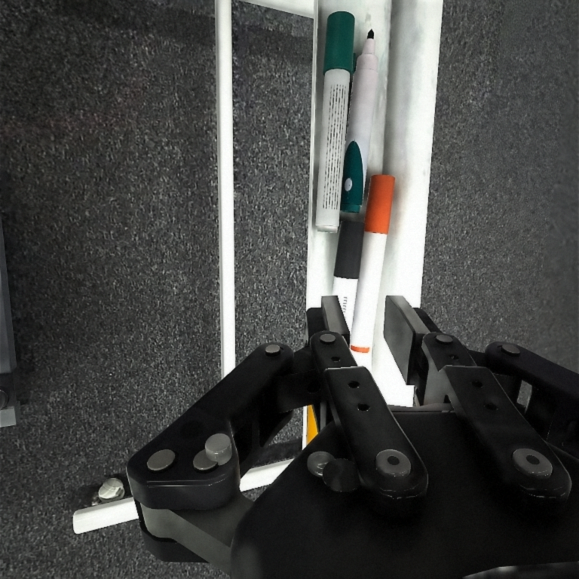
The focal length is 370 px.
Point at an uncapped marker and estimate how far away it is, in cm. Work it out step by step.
Location: (363, 84)
Endpoints: (348, 212), (371, 29)
Span in the image = √((371 - 348)² + (212 - 29)²) = 184 px
True span ≈ 12.5 cm
Depth = focal length × true span / span in the image = 370 × 12.5 / 184 = 25.1 cm
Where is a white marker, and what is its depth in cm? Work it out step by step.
Location: (335, 104)
Endpoints: (327, 232), (337, 68)
Span in the image = √((337 - 327)² + (232 - 68)²) = 164 px
True span ≈ 10.7 cm
Depth = focal length × true span / span in the image = 370 × 10.7 / 164 = 24.1 cm
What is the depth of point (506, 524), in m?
0.065
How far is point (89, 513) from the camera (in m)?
0.905
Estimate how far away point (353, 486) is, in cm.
6.6
